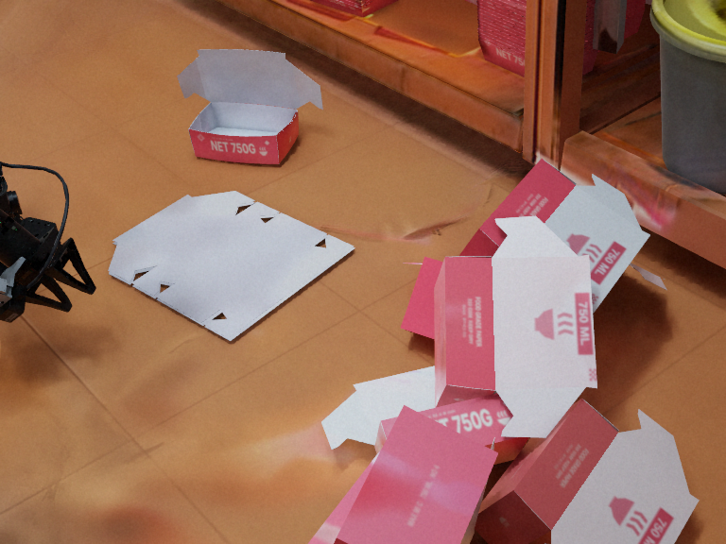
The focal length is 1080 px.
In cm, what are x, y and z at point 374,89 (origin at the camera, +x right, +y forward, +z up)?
(2.5, 224.5, 38.0)

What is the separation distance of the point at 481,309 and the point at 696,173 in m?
0.463

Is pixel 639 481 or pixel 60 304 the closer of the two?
pixel 639 481

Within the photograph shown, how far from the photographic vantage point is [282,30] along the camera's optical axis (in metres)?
2.265

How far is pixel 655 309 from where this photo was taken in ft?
5.349

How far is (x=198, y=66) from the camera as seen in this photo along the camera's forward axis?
6.746ft

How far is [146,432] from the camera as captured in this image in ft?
4.904

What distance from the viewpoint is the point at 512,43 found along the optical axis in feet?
6.137

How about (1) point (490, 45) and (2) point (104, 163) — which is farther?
(2) point (104, 163)

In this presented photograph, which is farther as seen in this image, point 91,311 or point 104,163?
point 104,163

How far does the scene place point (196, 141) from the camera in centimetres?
204.3

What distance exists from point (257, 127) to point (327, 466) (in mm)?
897

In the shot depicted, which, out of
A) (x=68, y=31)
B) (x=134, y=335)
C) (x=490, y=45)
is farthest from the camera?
(x=68, y=31)

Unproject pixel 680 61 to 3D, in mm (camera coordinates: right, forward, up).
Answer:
(443, 1507, 294)

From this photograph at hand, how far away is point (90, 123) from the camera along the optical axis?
7.249 ft

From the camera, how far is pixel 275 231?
72.48 inches

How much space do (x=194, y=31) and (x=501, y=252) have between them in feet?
4.575

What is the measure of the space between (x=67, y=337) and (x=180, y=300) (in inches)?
7.11

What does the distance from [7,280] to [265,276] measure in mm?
422

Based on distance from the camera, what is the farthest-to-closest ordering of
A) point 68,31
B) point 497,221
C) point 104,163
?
point 68,31 > point 104,163 > point 497,221

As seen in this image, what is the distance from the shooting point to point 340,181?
1.971 metres

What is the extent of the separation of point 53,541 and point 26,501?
0.084 metres

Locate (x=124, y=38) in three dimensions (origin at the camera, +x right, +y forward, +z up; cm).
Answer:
(-55.8, 252.6, 54.7)
